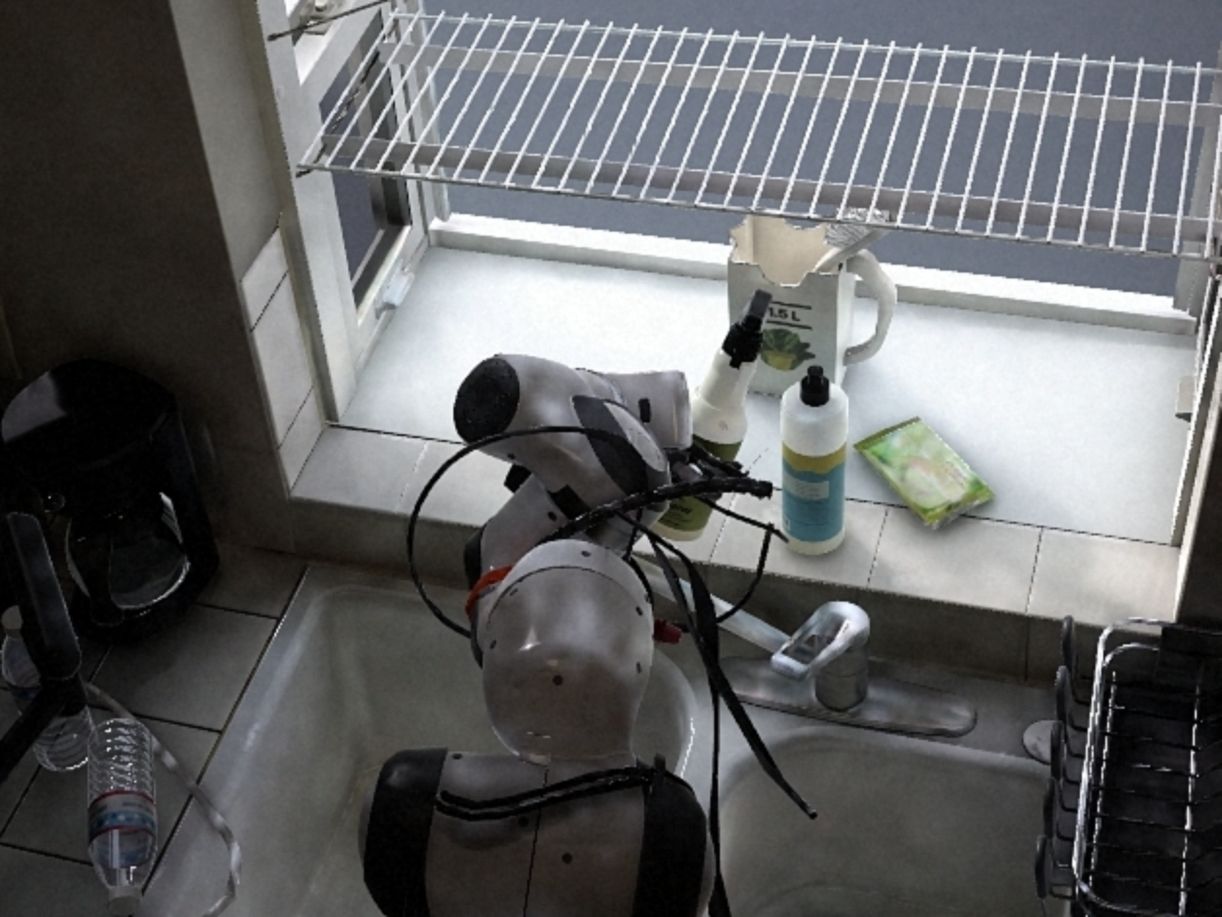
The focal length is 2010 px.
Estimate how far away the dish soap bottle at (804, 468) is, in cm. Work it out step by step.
True size ≈ 5.8 cm
Edges: (782, 468), (846, 468)
Size in the image = 846 - 782 = 64 px
Depth = focal length * true size / size in the image = 2010 * 5.8 / 64 = 182.2 cm
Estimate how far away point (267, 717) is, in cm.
197.2
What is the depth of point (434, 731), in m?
2.155
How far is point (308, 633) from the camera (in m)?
2.046
